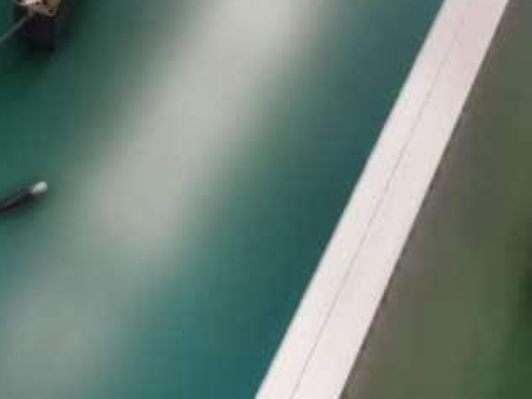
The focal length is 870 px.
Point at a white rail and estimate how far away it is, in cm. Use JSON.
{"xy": [399, 196], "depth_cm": 50.5}
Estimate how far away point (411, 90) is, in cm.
54.0
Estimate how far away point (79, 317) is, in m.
0.467
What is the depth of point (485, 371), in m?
0.480
